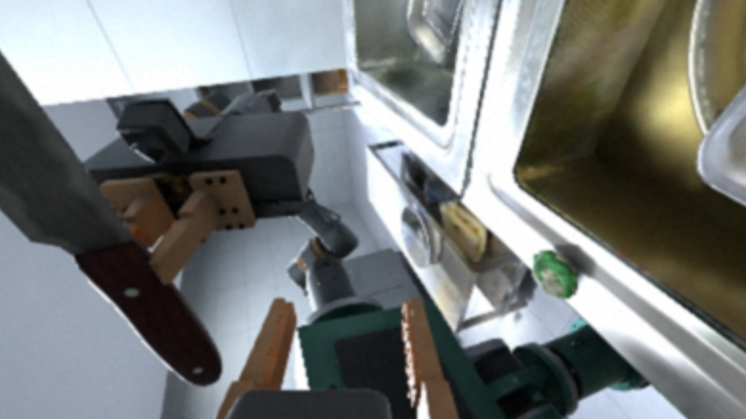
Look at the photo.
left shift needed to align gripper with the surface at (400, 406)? no
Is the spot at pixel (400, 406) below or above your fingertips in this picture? below
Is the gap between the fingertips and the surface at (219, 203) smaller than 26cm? yes
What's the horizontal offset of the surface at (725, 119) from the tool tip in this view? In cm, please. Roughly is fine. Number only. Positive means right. 27
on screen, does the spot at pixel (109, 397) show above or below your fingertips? below
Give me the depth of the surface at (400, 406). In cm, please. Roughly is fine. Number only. 39
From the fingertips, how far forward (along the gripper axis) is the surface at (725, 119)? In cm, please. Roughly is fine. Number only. 15
